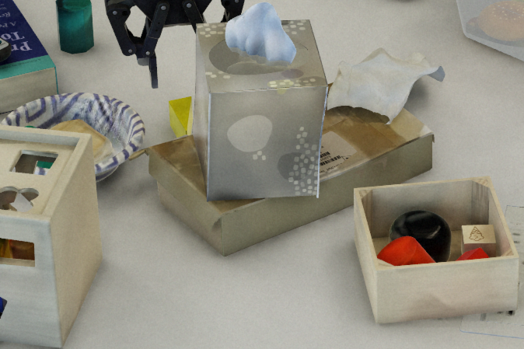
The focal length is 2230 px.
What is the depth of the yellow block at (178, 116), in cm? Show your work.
True size ~ 2.4 cm
Endpoints: (169, 117), (192, 116)
Size in pixels = sqrt((192 - 169)**2 + (117 - 116)**2) = 23 px
Distance = focal length * true size / size in pixels = 2230 * 2.4 / 23 = 232.7 cm
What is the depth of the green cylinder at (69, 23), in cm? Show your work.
True size ~ 3.8 cm
Endpoints: (57, 24), (92, 22)
Size in pixels = sqrt((92 - 57)**2 + (24 - 22)**2) = 35 px
Distance = focal length * true size / size in pixels = 2230 * 3.8 / 35 = 242.1 cm
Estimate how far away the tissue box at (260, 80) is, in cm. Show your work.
True size ~ 19.1 cm
Endpoints: (256, 198), (264, 2)
Size in pixels = sqrt((264 - 256)**2 + (198 - 2)**2) = 196 px
Distance = focal length * true size / size in pixels = 2230 * 19.1 / 196 = 217.3 cm
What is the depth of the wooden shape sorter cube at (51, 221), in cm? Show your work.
True size ~ 19.9 cm
Endpoints: (51, 129), (51, 346)
Size in pixels = 346 - 129 = 217 px
Distance = focal length * true size / size in pixels = 2230 * 19.9 / 217 = 204.5 cm
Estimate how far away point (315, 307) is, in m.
2.060
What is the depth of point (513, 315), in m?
2.041
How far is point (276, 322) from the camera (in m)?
2.042
